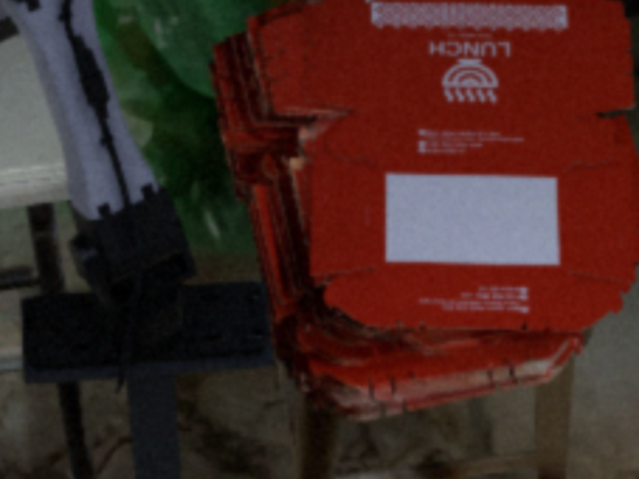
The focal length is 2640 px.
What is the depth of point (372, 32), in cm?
261.4
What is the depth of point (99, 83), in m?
2.052
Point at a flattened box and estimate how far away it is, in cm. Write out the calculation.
Location: (477, 187)
Endpoints: (338, 157), (613, 157)
Span in pixels = 613 - 338 = 275 px
Physical span ~ 26.4 cm
Depth = focal length * physical span / span in pixels = 2640 * 26.4 / 275 = 253.4 cm
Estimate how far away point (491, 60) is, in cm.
259.6
